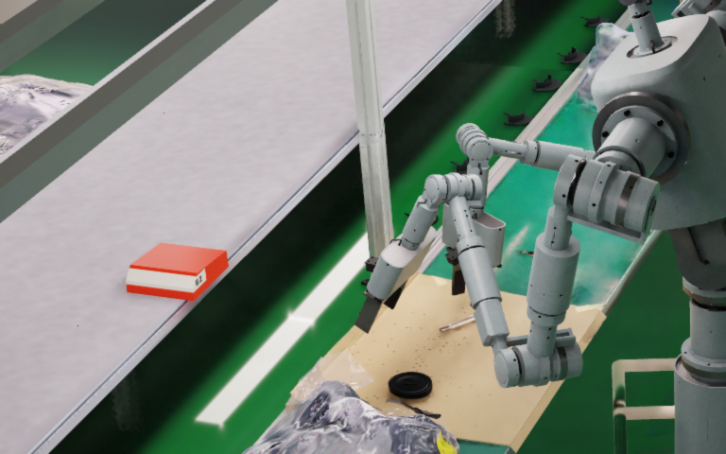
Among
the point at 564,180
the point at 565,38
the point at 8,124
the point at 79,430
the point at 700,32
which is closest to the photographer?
the point at 564,180

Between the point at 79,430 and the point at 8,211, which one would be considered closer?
the point at 8,211

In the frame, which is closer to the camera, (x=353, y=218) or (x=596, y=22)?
(x=353, y=218)

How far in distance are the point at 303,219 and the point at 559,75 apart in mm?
973

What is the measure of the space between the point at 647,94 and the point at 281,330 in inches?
44.08

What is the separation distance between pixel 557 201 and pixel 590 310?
93.6cm

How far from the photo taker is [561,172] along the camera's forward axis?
3408 mm

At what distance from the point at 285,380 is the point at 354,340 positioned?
0.162 metres

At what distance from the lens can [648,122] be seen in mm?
3556

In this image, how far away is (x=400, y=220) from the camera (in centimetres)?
479.2

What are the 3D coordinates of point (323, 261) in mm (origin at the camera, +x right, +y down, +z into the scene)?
(-84, 74, 4643)

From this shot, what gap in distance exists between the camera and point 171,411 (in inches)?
162.28

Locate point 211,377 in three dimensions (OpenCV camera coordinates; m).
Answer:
(-0.297, 0.295, 4.228)

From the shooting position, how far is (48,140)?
265.7 centimetres

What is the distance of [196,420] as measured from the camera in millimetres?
4086

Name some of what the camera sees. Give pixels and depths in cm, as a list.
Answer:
- pipe rack [653, 413]: 468.2 cm
- red box [187, 265]: 367.9 cm

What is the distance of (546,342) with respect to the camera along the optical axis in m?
3.619

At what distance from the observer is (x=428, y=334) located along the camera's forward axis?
428.0 cm
